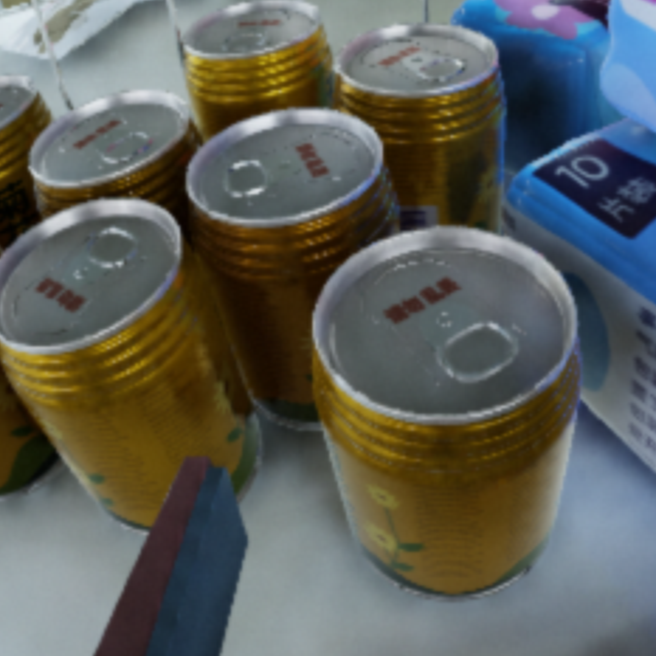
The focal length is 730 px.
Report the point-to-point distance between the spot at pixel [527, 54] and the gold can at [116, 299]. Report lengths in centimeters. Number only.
19.2
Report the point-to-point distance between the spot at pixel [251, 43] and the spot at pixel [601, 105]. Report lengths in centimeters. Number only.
14.4
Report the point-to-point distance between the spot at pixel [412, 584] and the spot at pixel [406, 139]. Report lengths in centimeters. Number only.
14.1
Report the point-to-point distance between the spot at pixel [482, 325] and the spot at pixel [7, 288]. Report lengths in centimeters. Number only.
12.8
